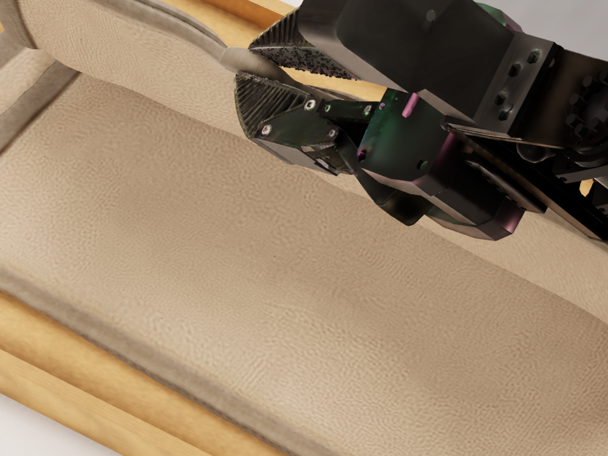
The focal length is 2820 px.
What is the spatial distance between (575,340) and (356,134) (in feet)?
0.716

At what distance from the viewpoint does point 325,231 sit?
4.498ft

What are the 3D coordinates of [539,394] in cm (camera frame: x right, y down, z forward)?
(10.9, 7.8, 131.3)

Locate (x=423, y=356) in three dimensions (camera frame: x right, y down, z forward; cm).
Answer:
(5.6, 6.0, 132.9)

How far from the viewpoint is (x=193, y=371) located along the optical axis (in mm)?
1324

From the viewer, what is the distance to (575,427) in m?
1.299

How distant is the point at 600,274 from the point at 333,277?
167mm

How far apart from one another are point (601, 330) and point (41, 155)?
0.292 m

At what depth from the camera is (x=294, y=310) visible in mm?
1342

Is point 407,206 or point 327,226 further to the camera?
point 327,226

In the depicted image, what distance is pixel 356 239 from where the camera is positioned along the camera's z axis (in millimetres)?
1367

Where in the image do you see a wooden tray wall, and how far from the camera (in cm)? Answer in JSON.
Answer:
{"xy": [61, 401], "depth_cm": 131.0}

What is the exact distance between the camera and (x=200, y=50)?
4.194ft

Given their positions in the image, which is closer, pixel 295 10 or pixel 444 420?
pixel 295 10

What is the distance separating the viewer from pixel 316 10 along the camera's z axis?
3.335 feet

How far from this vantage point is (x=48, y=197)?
138.9 centimetres

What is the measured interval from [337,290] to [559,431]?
0.130m

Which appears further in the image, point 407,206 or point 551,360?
point 551,360
